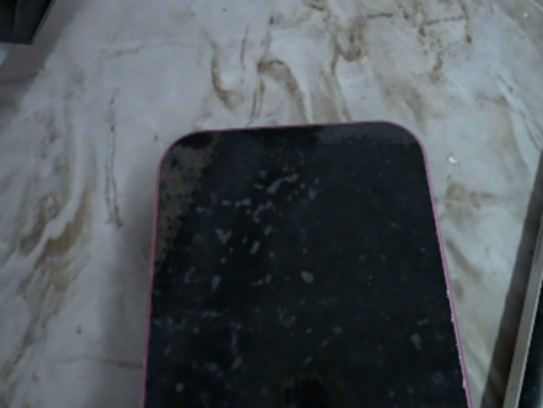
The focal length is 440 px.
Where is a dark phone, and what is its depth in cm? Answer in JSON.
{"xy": [287, 319], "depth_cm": 10.1}
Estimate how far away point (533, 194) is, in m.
0.160
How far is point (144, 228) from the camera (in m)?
0.157
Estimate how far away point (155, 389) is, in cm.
9.6
